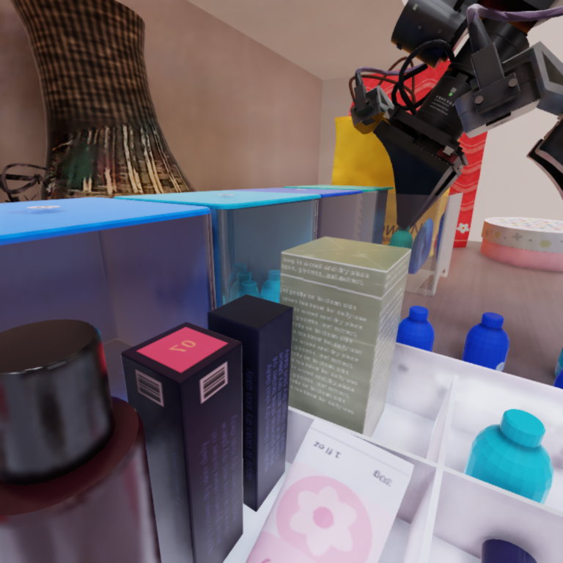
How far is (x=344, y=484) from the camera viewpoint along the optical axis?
10.3 centimetres

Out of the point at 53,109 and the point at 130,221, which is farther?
the point at 53,109

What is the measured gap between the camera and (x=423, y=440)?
162mm

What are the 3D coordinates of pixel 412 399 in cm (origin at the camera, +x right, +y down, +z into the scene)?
(7.3, 6.6, 17.9)

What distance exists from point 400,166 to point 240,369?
13.86 inches

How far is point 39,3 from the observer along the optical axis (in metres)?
0.47

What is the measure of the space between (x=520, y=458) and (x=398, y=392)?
70 mm

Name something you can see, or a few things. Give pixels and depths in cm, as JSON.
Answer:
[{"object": "pink white container", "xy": [351, 474], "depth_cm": 10.6}]

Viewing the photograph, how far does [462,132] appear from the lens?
353mm

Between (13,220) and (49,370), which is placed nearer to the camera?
(49,370)

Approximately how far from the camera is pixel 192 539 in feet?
0.30

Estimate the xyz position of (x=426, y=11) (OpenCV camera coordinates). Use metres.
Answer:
(0.145, -0.271, 0.321)

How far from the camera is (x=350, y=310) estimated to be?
5.00 inches

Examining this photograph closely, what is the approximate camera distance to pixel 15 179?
0.47 metres

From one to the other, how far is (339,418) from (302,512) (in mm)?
53

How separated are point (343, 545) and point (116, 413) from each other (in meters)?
0.07

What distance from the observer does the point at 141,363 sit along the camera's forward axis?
0.263 feet

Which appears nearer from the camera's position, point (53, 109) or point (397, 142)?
point (397, 142)
